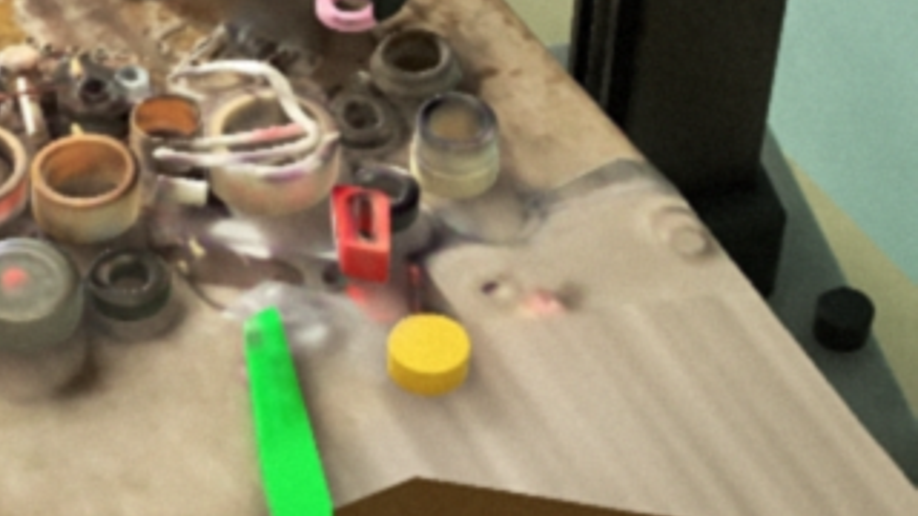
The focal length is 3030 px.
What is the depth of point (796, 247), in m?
2.169
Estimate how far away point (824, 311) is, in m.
2.084
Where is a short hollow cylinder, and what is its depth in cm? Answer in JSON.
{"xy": [84, 213], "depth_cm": 121.7}
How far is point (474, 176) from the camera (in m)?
1.239
